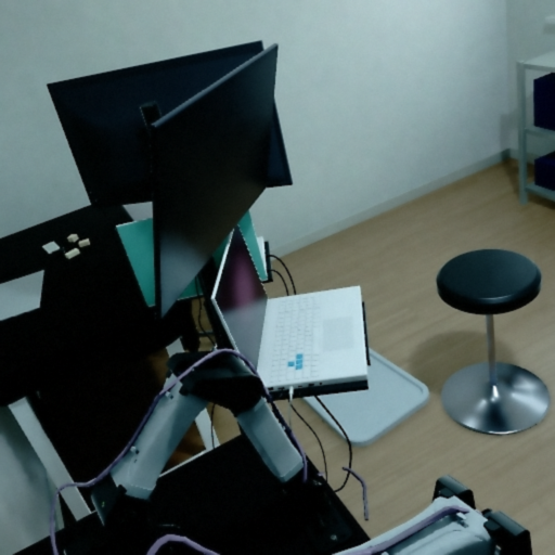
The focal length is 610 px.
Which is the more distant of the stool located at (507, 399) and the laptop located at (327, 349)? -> The stool
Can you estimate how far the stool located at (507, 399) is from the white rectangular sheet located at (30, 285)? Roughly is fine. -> Approx. 1.8 m
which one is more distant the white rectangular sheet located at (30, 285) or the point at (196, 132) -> The white rectangular sheet located at (30, 285)
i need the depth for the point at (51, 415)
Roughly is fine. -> Approx. 2.8 m
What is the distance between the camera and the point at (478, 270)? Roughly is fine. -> Approx. 2.0 m
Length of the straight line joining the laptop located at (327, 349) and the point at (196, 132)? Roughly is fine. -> Approx. 0.6 m
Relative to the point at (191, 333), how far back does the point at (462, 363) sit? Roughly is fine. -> Approx. 0.4 m
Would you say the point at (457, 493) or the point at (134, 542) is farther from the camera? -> The point at (134, 542)
